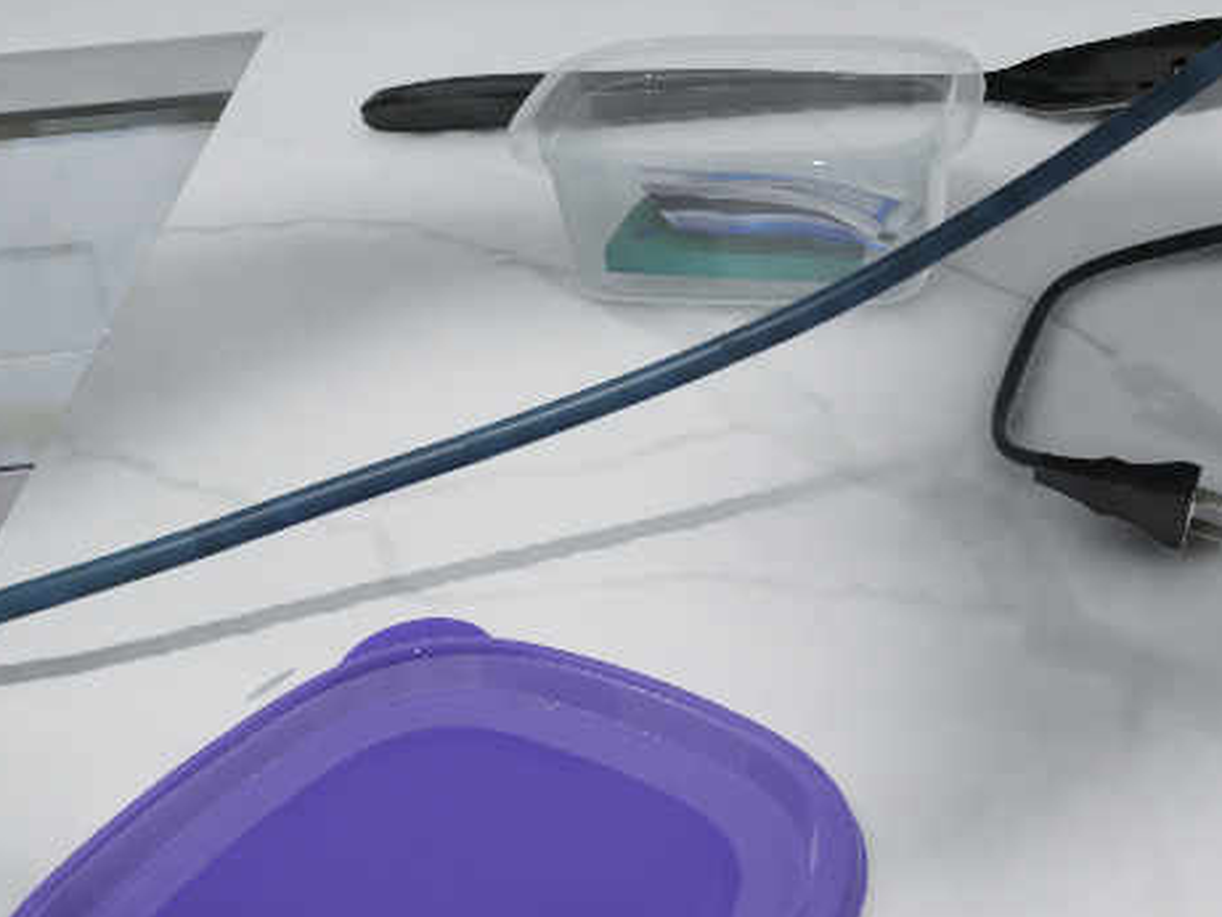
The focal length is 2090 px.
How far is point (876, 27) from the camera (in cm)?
94.2
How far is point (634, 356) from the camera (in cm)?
68.1
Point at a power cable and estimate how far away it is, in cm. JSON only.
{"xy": [629, 393], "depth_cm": 55.2}
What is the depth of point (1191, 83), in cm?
56.4
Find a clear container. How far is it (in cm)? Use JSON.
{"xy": [682, 144], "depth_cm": 77.0}
